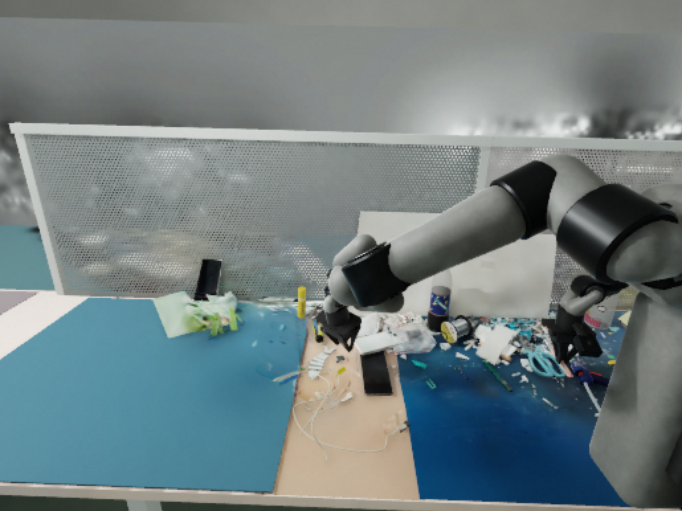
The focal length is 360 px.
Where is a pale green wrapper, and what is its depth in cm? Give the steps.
Position in the image: (183, 314)
Opposite edges: (159, 315), (234, 312)
Apparent size = sqrt((234 - 159)^2 + (315 - 312)^2) = 75 px
True size ≈ 22.9 cm
Depth = focal length * true size / apparent size = 360 * 22.9 / 75 = 109.9 cm
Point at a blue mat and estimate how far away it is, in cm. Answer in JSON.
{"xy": [186, 405], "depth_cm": 81.1}
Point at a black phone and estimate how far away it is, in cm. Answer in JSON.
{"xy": [383, 385], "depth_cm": 88.0}
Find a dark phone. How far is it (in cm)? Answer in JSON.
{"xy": [208, 269], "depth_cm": 120.4}
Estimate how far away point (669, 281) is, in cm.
38.5
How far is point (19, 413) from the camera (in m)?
0.78
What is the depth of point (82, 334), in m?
1.05
